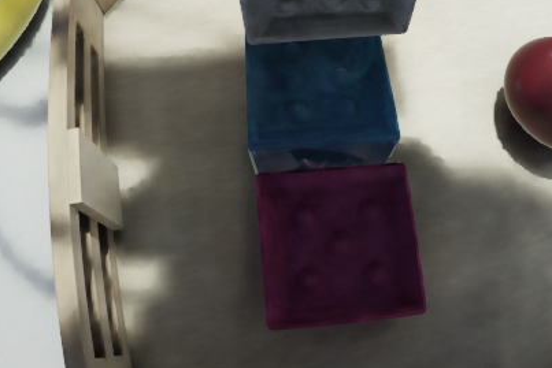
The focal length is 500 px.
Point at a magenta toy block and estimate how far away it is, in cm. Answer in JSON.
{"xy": [334, 274], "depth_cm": 16.0}
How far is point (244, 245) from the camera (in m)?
0.212
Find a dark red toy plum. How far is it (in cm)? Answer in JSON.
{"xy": [551, 77], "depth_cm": 19.7}
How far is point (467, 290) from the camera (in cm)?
20.4
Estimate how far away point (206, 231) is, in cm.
21.4
